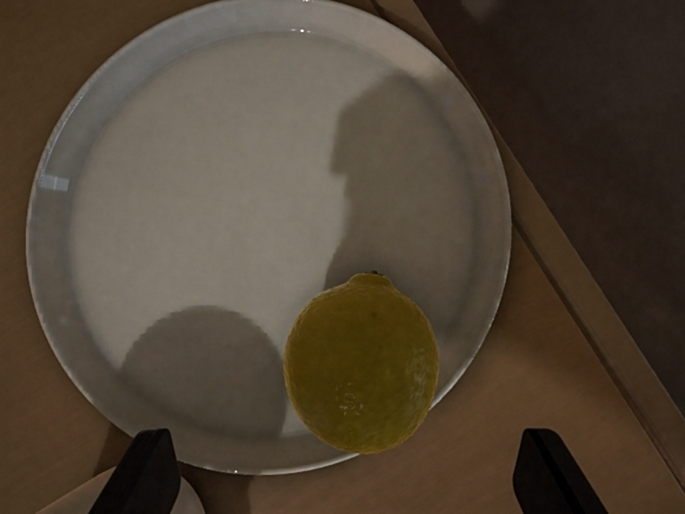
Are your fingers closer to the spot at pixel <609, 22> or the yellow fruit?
The yellow fruit.
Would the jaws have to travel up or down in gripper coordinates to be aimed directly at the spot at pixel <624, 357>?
Down.
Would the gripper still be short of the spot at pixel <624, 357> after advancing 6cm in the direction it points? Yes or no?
Yes.
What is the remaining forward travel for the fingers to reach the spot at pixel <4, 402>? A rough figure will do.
9cm.
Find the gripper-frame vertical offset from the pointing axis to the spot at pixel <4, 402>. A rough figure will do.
8cm down.
